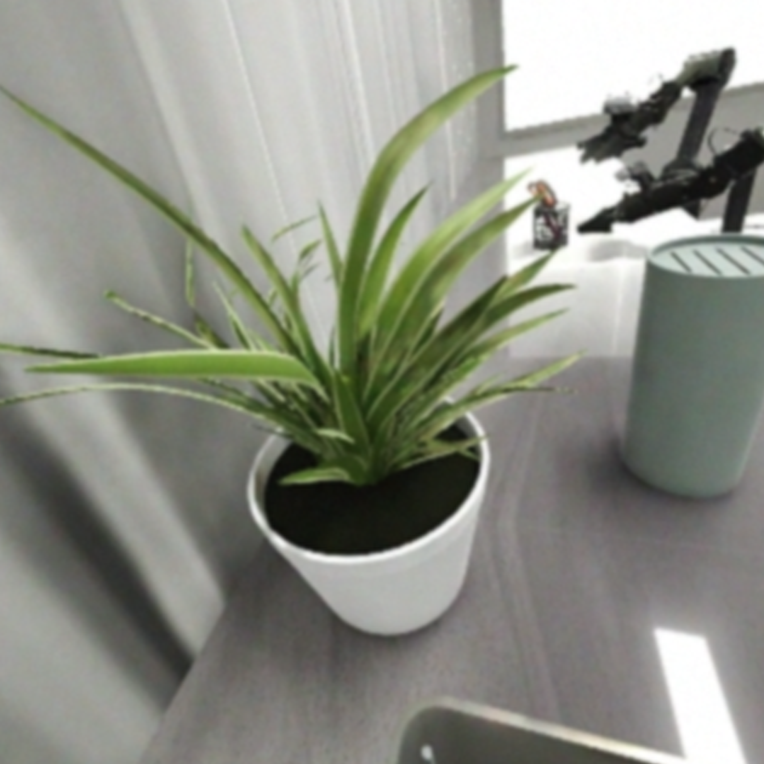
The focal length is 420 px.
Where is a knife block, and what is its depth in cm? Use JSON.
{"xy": [687, 350], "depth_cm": 33.1}
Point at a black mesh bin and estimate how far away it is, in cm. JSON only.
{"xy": [546, 246], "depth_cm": 104.8}
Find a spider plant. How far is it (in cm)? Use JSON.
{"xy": [382, 529], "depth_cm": 29.0}
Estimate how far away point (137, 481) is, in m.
0.314
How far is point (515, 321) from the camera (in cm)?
75.4
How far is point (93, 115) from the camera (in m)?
0.285
